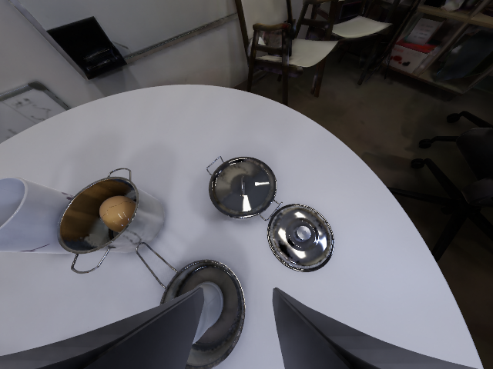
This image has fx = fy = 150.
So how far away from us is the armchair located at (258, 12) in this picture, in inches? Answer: Approx. 39.5 in.
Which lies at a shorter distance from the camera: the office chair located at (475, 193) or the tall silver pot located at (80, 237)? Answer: The tall silver pot.
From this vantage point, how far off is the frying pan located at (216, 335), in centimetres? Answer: Approx. 17.6 cm.
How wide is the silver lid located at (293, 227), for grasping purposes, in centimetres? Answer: Approx. 9.5 cm.
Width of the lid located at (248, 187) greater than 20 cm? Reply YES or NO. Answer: NO.
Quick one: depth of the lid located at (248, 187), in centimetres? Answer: Approx. 21.3 cm.
